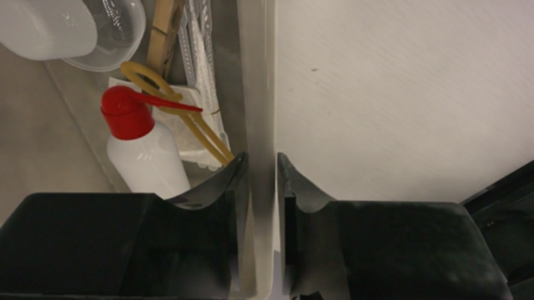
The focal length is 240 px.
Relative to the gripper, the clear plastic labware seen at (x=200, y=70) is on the left.
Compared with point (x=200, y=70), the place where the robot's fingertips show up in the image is lower.
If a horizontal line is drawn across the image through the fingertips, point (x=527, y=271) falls below it.
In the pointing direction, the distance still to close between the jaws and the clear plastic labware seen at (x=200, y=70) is 10.1 centimeters.
